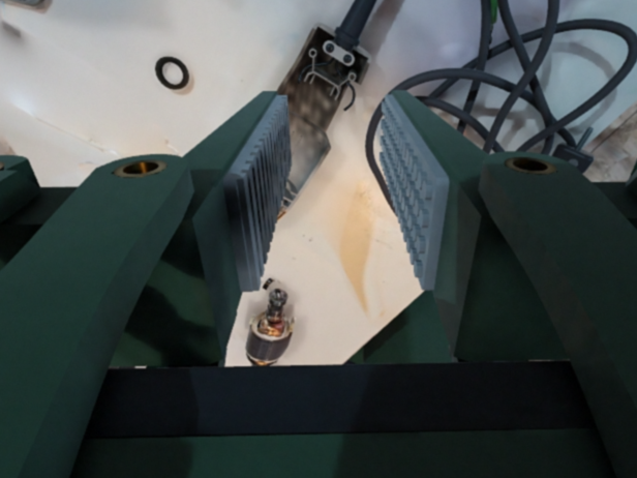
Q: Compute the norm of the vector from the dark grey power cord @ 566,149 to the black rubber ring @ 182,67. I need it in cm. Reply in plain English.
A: I'd say 27.4cm.
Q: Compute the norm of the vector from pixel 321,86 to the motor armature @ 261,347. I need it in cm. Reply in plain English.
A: I'd say 24.0cm.
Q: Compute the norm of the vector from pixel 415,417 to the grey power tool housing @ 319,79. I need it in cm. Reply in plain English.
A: I'd say 27.1cm.
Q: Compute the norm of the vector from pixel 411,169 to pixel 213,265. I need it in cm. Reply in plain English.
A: I'd say 4.0cm.
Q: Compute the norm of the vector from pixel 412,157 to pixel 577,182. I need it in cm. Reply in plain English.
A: I'd say 3.3cm.
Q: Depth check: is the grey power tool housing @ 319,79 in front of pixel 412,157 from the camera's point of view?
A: no
